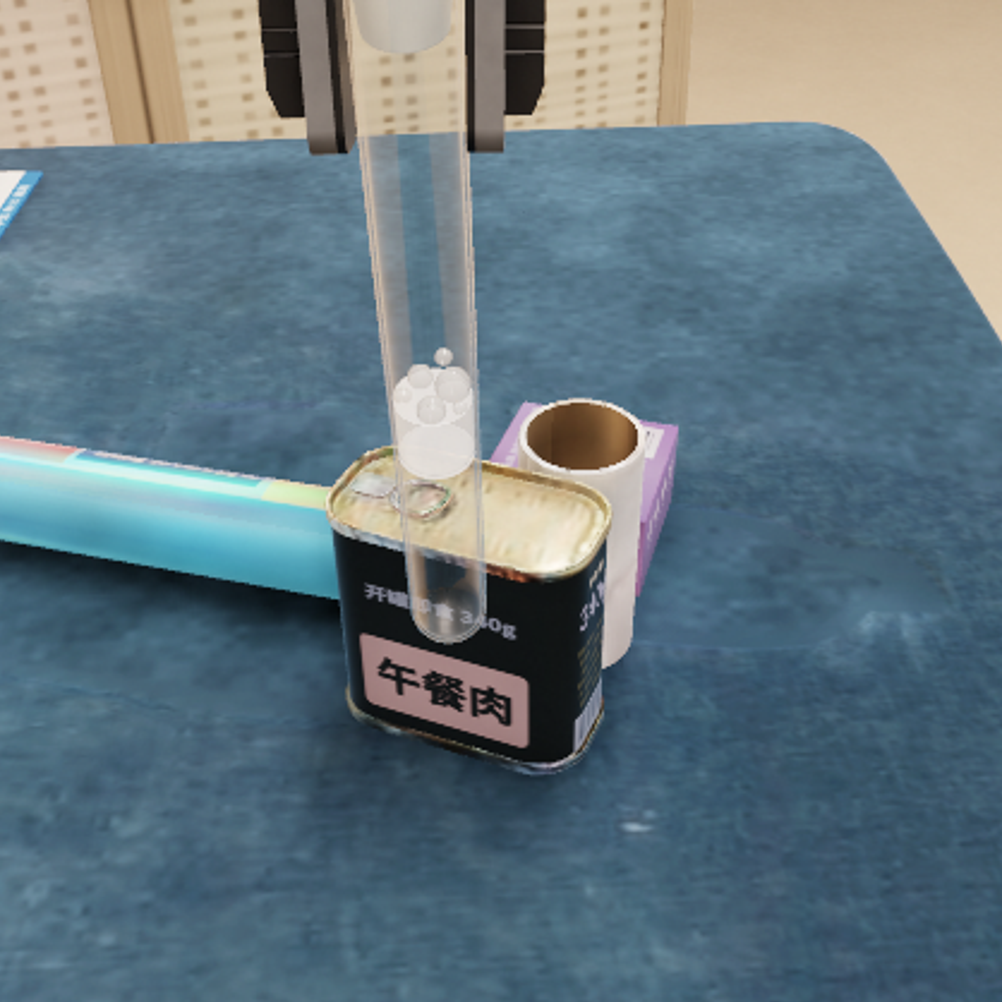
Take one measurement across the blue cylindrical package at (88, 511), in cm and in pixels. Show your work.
Real span ≈ 4.3 cm
Endpoints: (82, 553), (99, 451)
Span in pixels = sqrt((99 - 82)^2 + (553 - 451)^2) = 103 px
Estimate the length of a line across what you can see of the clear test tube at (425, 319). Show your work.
Real span ≈ 2.0 cm
Endpoints: (379, 323), (474, 315)
Span in pixels = sqrt((474 - 379)^2 + (323 - 315)^2) = 95 px
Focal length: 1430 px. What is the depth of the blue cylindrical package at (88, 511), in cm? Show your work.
Depth = focal length * real span / span in pixels = 1430 * 4.3 / 103 = 59.7 cm
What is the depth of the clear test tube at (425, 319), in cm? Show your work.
Depth = focal length * real span / span in pixels = 1430 * 2.0 / 95 = 30.1 cm
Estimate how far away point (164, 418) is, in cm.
70.1
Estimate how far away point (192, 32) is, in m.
1.220
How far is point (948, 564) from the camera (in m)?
0.599
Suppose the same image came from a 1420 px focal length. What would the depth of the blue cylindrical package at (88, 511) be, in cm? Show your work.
Depth = focal length * real span / span in pixels = 1420 * 4.3 / 103 = 59.3 cm
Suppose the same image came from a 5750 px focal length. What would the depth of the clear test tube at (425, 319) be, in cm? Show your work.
Depth = focal length * real span / span in pixels = 5750 * 2.0 / 95 = 121.1 cm
